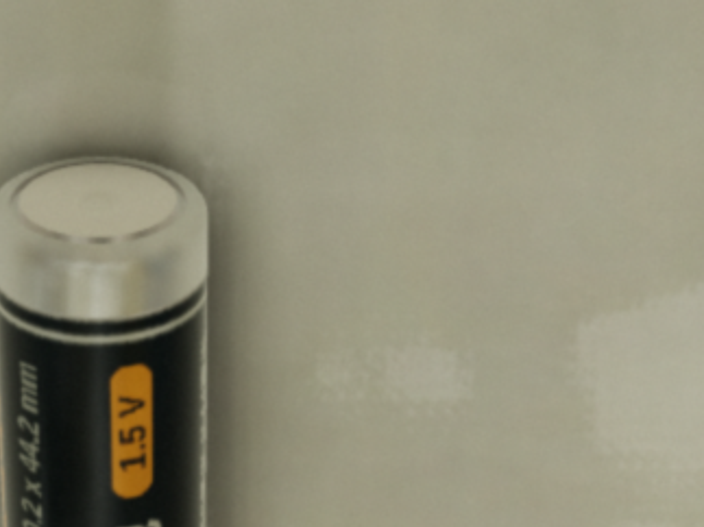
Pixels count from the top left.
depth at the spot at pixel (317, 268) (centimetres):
11.1
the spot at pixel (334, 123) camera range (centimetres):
10.7
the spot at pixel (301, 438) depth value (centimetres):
11.6
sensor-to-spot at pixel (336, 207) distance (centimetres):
10.9
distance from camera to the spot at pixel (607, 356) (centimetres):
11.5
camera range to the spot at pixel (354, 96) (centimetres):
10.6
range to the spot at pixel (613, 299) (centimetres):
11.3
